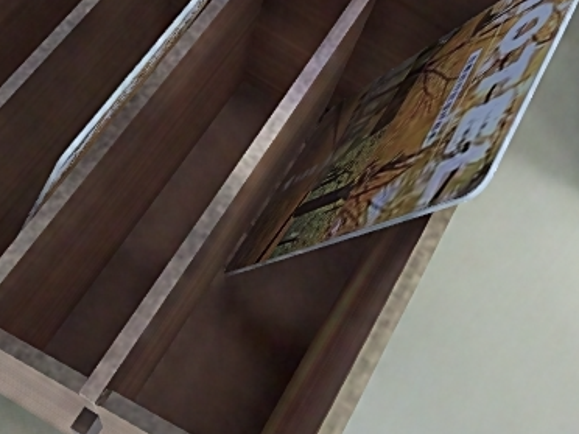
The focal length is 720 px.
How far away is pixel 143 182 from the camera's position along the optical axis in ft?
0.524

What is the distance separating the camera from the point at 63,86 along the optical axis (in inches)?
6.04

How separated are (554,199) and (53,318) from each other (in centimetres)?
20.4

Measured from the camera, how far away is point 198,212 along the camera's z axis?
180mm

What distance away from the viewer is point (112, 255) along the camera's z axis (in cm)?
17.1

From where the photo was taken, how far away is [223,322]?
0.529 ft

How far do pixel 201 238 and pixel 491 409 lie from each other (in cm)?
16.9

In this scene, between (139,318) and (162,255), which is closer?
(139,318)

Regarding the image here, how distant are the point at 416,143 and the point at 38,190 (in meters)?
0.097

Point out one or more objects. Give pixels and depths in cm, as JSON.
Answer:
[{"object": "card", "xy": [377, 167], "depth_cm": 12.7}]

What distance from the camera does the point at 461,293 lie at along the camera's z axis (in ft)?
0.855

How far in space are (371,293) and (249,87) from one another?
0.322ft

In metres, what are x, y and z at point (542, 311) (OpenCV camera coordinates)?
(0.092, 0.035, 0.264)

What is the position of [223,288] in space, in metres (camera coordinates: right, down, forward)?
(-0.015, 0.016, 0.164)

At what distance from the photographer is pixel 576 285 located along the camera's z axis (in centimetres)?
27.1

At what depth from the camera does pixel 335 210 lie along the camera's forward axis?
13.0 centimetres

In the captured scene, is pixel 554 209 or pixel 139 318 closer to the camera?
pixel 139 318

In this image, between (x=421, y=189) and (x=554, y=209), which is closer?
(x=421, y=189)
